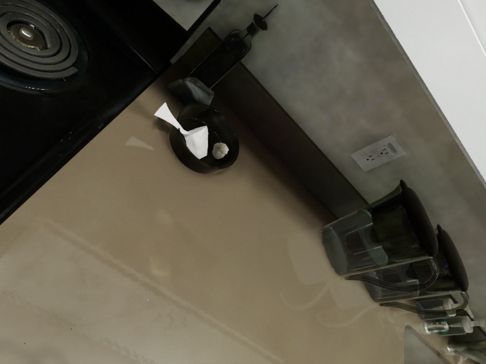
Find the depth of the water filter pitcher at (401, 237). Measure in cm. Answer: 74.0 cm
Edge to edge, how wide is the water filter pitcher at (401, 237) (cm)? Answer: 26.4 cm
What's the distance from my viewpoint to the dark bottle (cm)? Answer: 62.4 cm
